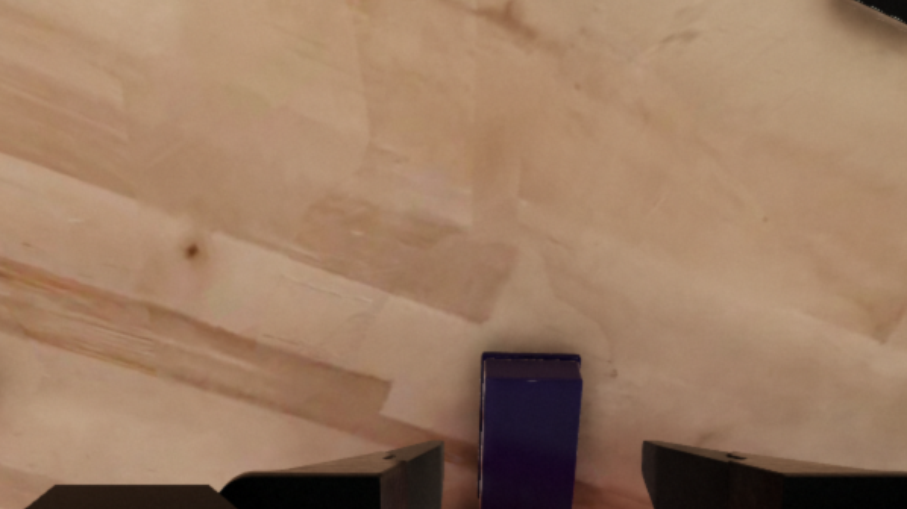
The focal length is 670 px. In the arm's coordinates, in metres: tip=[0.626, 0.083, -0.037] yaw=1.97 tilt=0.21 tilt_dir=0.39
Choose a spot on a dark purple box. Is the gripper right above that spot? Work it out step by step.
Dark purple box: pixel (531, 423)
Spot straight below the gripper: (536, 405)
Gap right in the image ≈ -0.001 m
Gap up in the image ≈ -0.006 m
Image right, in the arm's axes = (cos(yaw), sin(yaw)) = (cos(1.97), sin(1.97)) = (-0.389, 0.921)
Image up, in the arm's axes = (-sin(yaw), cos(yaw)) = (-0.921, -0.389)
Move = gap right × image right + gap up × image up = -0.001 × (-0.389, 0.921) + (-0.006) × (-0.921, -0.389) = (0.006, 0.001) m
Target = tip + move = (0.626, 0.083) + (0.006, 0.001) = (0.632, 0.084) m
Length of the move = √(0.006² + 0.001²) = 0.006 m
Lined up (within 0.02 m)? 0.006 < 0.02, so yes
